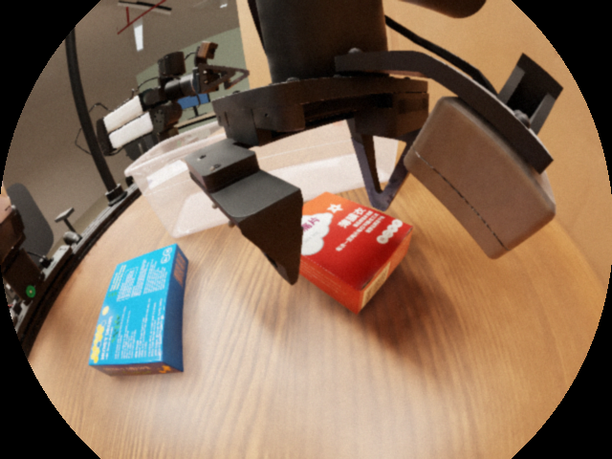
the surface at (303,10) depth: 4.6 cm
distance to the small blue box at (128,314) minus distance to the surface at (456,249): -4.4 cm
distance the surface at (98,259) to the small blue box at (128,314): 20.4 cm
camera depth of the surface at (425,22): 33.7 cm
